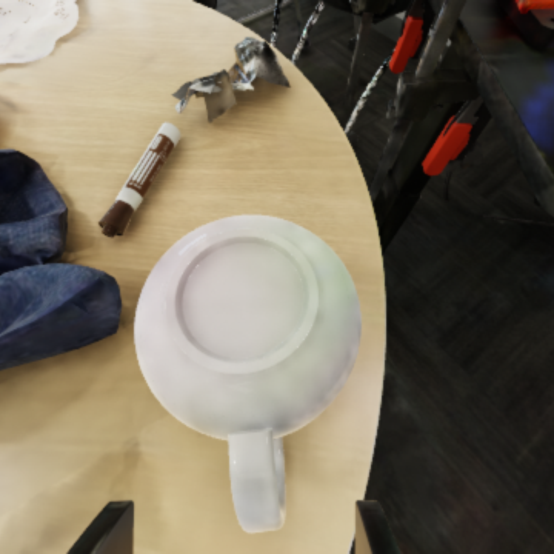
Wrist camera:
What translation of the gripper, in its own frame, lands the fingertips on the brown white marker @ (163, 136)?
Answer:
99 millimeters to the left; 209 millimeters up; 159 millimeters forward
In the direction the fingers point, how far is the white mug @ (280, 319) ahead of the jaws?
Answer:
24 millimeters
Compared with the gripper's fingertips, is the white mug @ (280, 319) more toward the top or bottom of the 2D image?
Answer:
top
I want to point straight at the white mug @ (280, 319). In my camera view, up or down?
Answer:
up
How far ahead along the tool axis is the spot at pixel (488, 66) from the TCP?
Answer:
116 millimeters
